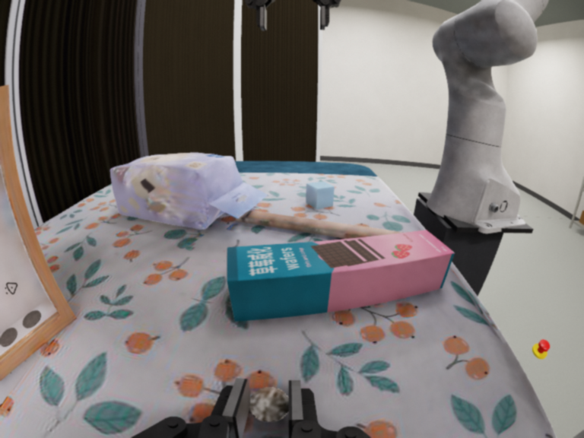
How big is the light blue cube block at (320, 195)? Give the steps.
True size ~ 4.8 cm
Edge pixels: (320, 181), (320, 209)
Size in the image = 209 - 181 = 28 px
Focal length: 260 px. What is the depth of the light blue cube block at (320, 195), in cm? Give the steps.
Distance from the camera = focal length * true size / size in the image = 260 * 4.8 / 28 = 44.6 cm
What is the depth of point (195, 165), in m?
0.339
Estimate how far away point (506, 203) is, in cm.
35.3
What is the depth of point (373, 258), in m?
0.210
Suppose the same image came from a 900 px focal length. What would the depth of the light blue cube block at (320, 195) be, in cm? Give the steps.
Distance from the camera = focal length * true size / size in the image = 900 * 4.8 / 28 = 154.3 cm
